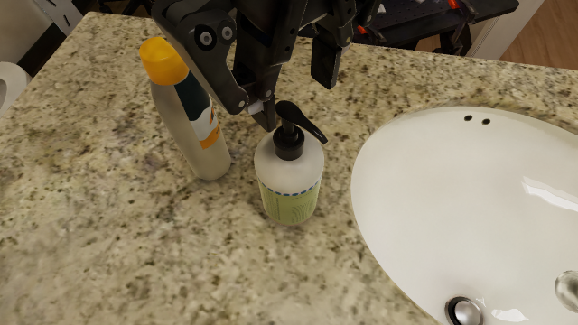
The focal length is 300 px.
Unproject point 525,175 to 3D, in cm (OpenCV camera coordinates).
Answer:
(40.4, 2.2, 51.1)

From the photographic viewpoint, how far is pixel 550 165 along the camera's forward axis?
1.635 ft

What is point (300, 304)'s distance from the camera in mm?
322

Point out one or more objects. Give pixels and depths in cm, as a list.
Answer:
- spray container (173,100): 26.1 cm
- soap pump bottle (289,178): 26.1 cm
- sink drain stopper (472,314): 44.4 cm

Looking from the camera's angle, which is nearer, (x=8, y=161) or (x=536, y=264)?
(x=8, y=161)

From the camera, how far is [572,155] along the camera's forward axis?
0.481 m

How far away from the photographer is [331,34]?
7.58 inches

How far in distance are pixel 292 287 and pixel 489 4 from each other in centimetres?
86.0

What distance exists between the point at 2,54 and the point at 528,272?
2.154 m

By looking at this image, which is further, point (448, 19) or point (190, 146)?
point (448, 19)

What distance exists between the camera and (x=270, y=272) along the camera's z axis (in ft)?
1.110

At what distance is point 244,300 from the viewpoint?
32.4cm

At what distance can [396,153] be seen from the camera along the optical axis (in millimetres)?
521

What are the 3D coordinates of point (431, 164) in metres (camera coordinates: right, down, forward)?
(0.252, 0.004, 0.531)

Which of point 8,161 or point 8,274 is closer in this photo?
point 8,274

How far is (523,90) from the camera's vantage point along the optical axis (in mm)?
469

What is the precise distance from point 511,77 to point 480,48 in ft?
4.258

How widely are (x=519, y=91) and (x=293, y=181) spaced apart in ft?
1.415
